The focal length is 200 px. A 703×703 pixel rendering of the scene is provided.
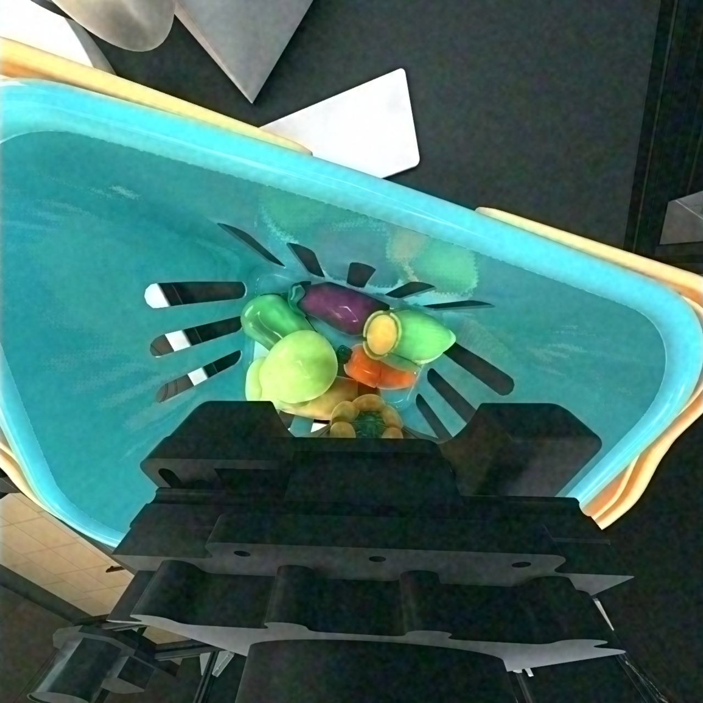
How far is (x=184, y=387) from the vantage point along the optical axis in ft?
0.581

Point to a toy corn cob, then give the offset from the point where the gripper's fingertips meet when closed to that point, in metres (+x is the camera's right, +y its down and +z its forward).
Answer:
(423, 328), offset (0.036, -0.073, -0.027)

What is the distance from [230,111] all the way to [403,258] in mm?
175

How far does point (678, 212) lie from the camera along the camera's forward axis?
135 millimetres

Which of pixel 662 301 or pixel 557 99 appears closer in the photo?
pixel 662 301

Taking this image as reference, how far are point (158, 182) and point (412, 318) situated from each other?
12.3cm

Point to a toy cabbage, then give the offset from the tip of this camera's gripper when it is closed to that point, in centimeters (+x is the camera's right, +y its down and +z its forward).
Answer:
[291,375], offset (-4.3, -4.4, -4.4)

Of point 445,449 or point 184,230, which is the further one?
point 184,230

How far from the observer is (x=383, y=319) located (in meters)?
0.134

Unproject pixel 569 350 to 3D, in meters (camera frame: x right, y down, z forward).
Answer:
(0.098, 0.000, 0.092)

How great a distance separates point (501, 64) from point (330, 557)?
0.827 ft

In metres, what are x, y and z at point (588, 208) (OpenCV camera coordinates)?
(0.181, -0.109, 0.156)

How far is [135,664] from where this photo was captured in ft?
1.462

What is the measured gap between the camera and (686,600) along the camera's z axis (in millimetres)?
217

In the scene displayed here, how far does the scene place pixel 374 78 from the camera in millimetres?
131

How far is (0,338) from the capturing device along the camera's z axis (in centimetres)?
6.5

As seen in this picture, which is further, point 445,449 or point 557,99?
point 557,99

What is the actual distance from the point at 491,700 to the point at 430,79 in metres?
0.252

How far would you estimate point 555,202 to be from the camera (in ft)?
0.508

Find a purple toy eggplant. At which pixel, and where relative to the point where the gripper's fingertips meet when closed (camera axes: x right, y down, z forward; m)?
(333,310), offset (-0.022, -0.087, -0.014)
